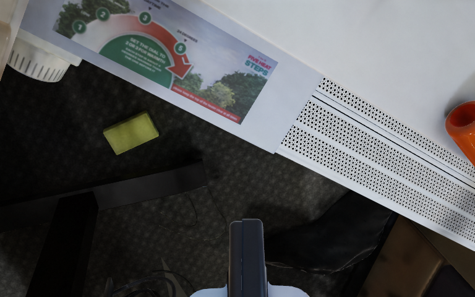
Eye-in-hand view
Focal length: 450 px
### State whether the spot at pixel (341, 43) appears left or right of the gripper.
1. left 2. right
2

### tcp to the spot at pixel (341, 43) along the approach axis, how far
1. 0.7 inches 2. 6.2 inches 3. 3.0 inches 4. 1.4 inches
2

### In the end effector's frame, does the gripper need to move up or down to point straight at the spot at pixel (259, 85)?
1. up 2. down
2

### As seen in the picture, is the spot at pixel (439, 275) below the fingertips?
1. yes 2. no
1

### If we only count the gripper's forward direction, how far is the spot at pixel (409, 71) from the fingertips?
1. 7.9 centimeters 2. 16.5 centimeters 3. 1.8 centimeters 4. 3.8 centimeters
2

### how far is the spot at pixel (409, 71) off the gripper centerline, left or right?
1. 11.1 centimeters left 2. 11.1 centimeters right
2

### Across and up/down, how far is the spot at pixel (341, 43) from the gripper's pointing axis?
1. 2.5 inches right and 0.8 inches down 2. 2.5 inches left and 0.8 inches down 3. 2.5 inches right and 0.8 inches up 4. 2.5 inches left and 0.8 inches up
3

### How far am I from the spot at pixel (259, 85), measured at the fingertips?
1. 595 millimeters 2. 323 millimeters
2

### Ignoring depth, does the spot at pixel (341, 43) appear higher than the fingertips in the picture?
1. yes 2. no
1

